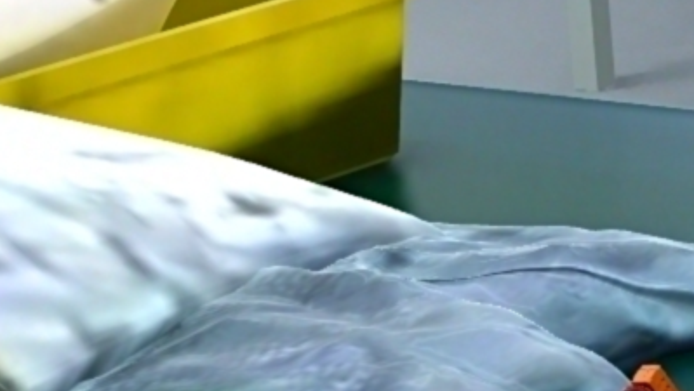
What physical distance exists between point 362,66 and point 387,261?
302mm

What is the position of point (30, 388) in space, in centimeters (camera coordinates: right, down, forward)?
(-12.2, 7.4, 163.8)

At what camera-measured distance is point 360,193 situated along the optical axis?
205.2 cm

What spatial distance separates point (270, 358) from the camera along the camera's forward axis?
5.458ft

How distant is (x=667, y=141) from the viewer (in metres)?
2.09

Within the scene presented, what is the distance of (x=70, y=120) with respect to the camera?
186.5 cm

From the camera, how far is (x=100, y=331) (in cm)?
168.4

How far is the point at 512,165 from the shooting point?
6.809ft

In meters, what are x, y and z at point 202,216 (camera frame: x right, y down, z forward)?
(-0.061, 0.009, 1.792)

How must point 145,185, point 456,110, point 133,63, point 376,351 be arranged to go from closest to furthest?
point 376,351 → point 145,185 → point 133,63 → point 456,110

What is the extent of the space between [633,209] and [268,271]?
10.53 inches

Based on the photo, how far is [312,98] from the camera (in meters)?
2.05

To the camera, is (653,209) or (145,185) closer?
(145,185)

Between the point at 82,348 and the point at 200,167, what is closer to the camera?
the point at 82,348

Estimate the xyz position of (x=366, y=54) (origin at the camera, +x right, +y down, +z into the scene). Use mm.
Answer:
(9, -69, 2072)

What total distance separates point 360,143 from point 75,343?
1.436ft

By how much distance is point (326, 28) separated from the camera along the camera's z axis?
2049 millimetres

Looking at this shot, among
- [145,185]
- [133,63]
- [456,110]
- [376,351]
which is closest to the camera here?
[376,351]

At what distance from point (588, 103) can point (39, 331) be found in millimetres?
581

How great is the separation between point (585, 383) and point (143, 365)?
0.17m

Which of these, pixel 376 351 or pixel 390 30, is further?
pixel 390 30

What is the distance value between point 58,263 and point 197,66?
0.987 ft

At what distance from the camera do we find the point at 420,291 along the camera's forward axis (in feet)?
5.71
